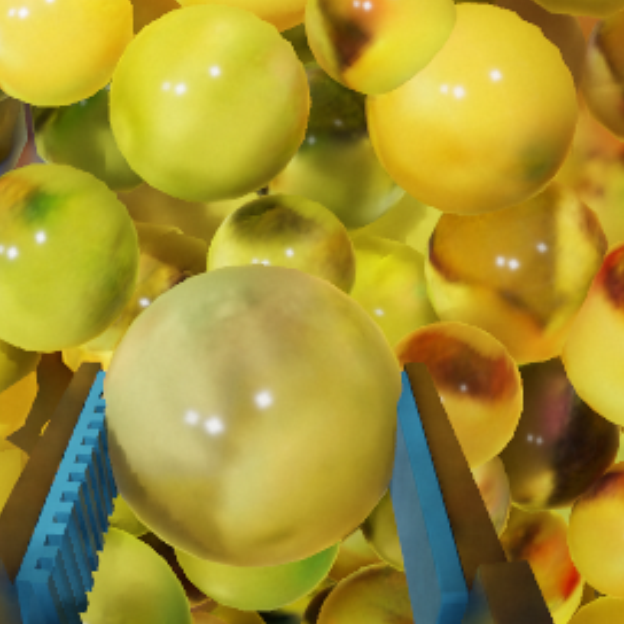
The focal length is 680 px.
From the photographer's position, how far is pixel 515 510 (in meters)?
0.22

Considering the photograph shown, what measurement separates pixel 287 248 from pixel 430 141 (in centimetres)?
4.3

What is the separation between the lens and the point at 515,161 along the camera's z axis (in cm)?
15.1

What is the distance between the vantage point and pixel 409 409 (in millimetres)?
103

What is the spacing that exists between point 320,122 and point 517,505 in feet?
0.45

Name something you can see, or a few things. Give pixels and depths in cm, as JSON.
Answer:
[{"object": "yellow citrus fruit", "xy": [260, 437], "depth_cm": 9.0}]

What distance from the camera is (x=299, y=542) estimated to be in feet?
0.32

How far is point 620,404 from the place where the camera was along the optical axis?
0.528ft

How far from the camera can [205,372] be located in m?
0.09

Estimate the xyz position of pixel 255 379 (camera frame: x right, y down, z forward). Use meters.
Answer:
(-0.008, 0.009, 0.091)

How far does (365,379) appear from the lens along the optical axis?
98mm

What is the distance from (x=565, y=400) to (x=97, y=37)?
16.6cm

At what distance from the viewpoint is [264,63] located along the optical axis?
0.440ft

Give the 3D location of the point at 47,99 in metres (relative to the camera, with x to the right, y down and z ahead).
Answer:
(-0.060, -0.048, 0.142)

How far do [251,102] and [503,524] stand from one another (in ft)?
0.46
